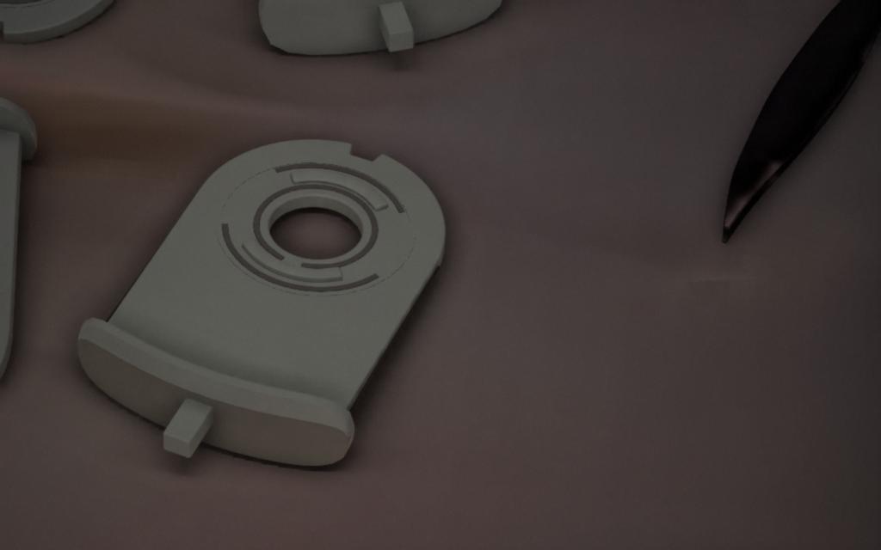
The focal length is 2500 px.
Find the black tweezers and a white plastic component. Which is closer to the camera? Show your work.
Black tweezers: at (808, 95), depth ≈ 58.1 cm
White plastic component: at (203, 324), depth ≈ 52.6 cm
Compare the depths: 52.6 < 58.1
Closer to the camera: white plastic component
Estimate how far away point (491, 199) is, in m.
0.565
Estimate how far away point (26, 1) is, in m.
0.593
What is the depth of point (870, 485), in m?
0.517
